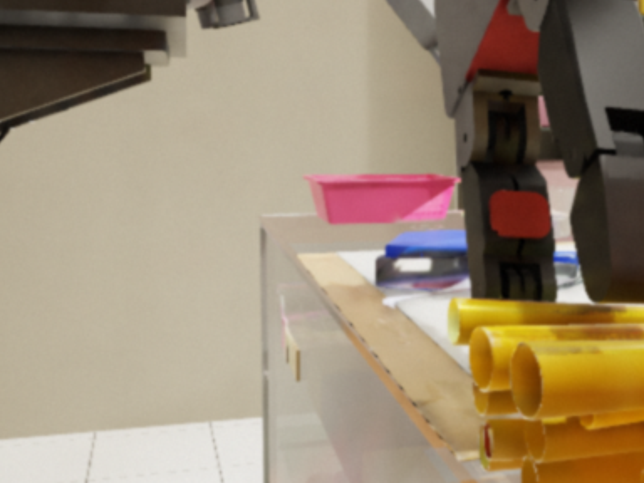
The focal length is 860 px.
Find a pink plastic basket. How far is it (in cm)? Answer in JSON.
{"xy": [418, 195], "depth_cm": 150.6}
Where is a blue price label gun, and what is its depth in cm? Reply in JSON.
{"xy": [440, 255], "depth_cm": 81.6}
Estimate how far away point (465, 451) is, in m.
0.412
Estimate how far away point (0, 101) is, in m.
0.618
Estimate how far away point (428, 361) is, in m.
0.577
